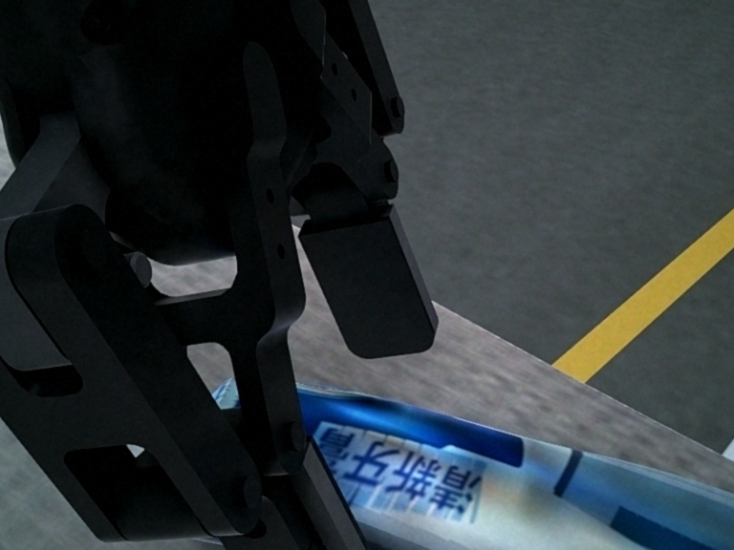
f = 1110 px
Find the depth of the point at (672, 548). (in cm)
The depth is 22.5 centimetres.

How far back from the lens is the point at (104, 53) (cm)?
The depth is 15.1 centimetres.

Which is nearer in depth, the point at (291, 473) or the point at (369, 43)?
The point at (291, 473) is in front.

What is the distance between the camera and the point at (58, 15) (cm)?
It's about 14.7 centimetres away.

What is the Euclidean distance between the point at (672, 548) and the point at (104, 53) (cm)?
They're about 14.9 centimetres apart.

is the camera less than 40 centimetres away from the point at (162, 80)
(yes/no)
Yes

